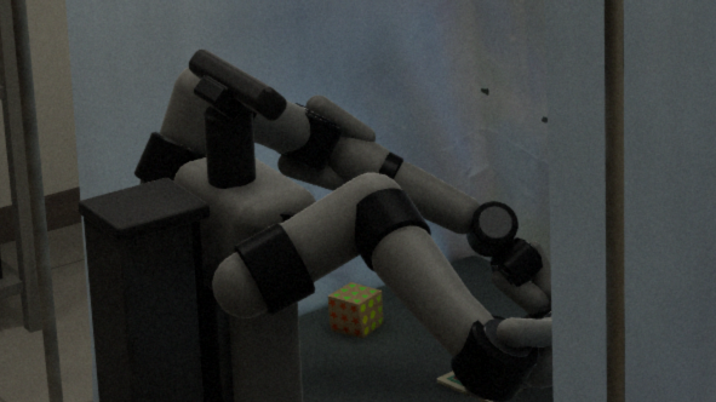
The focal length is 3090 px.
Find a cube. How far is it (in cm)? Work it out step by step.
Location: (351, 308)
Endpoints: (328, 310), (382, 310)
Size in pixels = 382 - 328 = 54 px
Real size: about 8.0 cm
Distance from the camera = focal length * real size / size in pixels = 3090 * 8.0 / 54 = 457.8 cm
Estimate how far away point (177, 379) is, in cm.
382.2
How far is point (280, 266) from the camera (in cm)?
367.7
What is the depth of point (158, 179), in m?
3.821
